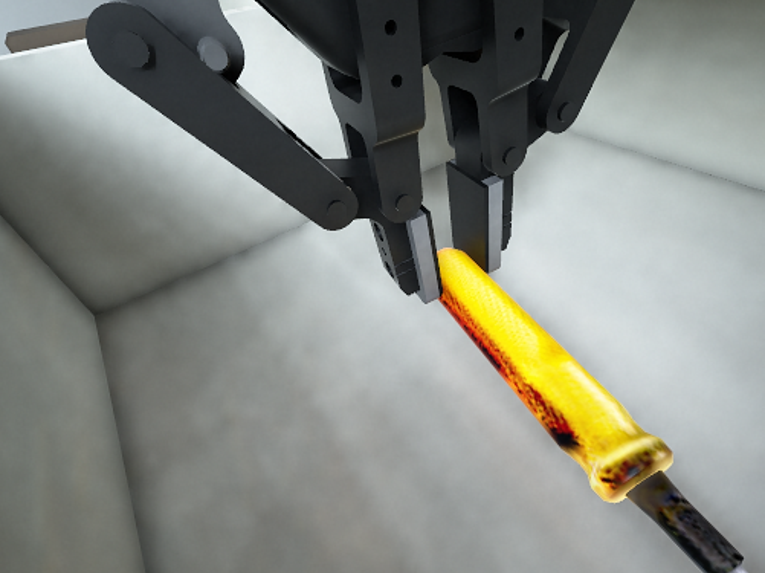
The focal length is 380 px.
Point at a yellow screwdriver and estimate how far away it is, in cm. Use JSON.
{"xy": [573, 402], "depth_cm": 9.4}
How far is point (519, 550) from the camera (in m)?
0.118
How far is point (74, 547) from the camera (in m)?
0.099
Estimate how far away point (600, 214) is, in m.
0.236
